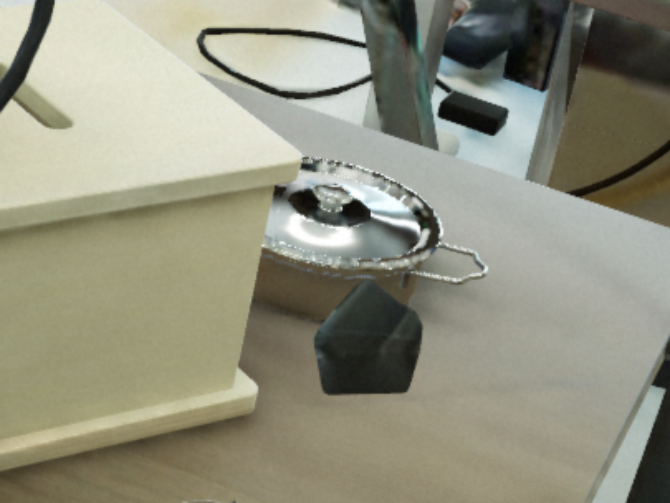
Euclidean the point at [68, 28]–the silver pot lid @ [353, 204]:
16.0 centimeters.
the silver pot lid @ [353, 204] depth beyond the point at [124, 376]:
15.0 centimeters.
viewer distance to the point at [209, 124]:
85.9 centimeters.
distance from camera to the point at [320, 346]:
47.0 centimeters.
